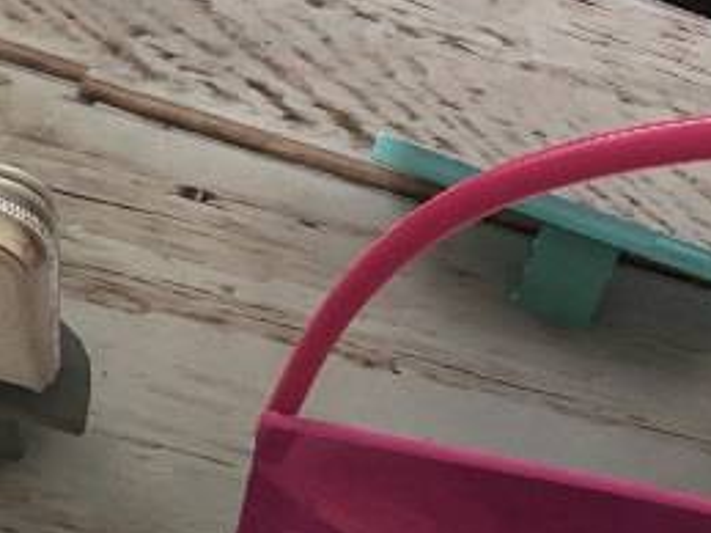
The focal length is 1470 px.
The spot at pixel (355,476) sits 33.6 cm from the camera.
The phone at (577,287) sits 54.6 cm from the camera.
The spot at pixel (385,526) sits 35.9 cm from the camera.
